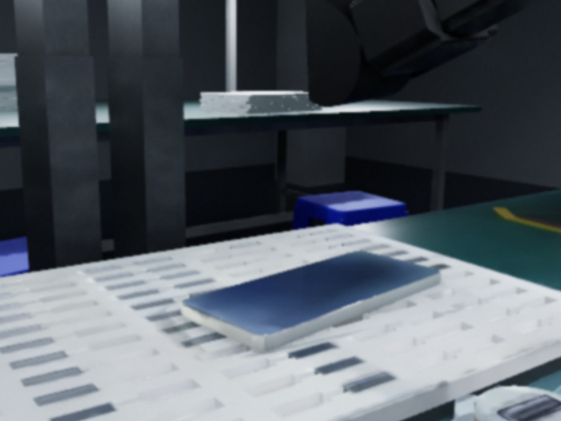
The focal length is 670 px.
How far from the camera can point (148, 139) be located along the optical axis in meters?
0.646

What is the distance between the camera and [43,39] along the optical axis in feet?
1.869

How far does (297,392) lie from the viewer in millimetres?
281

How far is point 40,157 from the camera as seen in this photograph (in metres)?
0.602

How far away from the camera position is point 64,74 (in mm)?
582

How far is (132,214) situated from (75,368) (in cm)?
39.2

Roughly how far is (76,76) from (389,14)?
285mm

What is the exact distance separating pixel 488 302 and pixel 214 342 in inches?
6.63

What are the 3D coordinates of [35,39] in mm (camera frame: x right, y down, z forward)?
(-216, -151, 584)

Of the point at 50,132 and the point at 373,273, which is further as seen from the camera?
the point at 50,132

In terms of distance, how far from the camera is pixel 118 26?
25.98 inches

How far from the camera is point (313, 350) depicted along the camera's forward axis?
0.323 metres

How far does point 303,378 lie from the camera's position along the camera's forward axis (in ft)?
0.960

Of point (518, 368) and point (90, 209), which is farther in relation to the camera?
point (90, 209)

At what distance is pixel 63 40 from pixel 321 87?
25.8 centimetres

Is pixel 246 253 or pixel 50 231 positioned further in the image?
pixel 50 231

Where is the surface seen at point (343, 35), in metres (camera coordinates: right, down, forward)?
(0.061, -0.169, 0.653)
